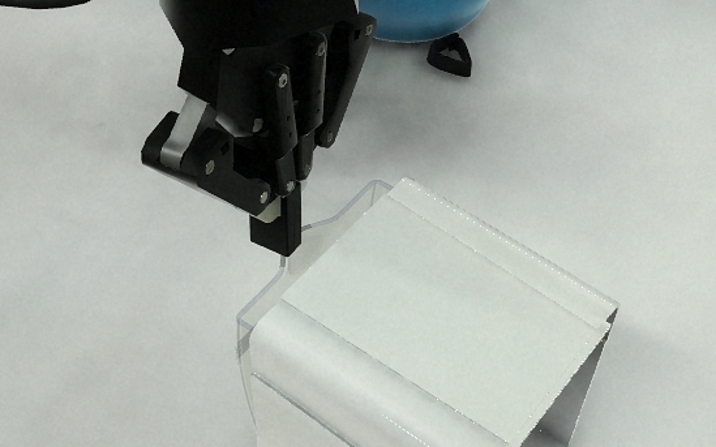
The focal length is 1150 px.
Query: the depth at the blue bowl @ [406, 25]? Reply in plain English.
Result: Looks like 75.9cm.
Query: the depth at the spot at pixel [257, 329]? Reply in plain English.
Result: Looks like 47.7cm.
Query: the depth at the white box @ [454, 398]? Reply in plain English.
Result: Looks like 45.7cm.
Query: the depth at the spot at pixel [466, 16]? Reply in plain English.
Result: Looks like 77.2cm.
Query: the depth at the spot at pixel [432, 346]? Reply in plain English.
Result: Looks like 47.2cm.
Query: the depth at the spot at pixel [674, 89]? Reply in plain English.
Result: Looks like 77.3cm.
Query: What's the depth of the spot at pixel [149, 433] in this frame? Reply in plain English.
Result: Maybe 59.9cm.
